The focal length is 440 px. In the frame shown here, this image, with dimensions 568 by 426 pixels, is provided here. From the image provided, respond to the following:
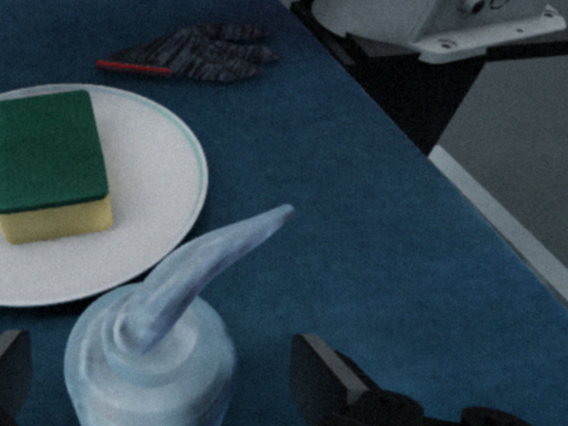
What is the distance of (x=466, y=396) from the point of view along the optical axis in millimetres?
236

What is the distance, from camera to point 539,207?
5.117 ft

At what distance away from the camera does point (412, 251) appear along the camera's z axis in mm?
292

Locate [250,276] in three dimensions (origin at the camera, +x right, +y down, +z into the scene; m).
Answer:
(-0.024, 0.036, 0.251)

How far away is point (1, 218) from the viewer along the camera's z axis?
0.200 metres

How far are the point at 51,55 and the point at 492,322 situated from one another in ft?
1.271

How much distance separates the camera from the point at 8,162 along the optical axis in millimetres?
218

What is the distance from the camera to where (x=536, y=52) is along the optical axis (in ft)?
1.627

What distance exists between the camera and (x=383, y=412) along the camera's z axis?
10.3 centimetres

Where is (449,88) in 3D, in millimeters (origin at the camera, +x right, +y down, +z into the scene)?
(139, -119, 512)

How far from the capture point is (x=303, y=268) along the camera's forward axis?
10.39 inches

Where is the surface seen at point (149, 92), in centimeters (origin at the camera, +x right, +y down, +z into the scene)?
(-11.7, -10.1, 35.5)

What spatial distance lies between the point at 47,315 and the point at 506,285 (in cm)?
24.8

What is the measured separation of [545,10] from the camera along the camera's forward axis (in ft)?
1.761
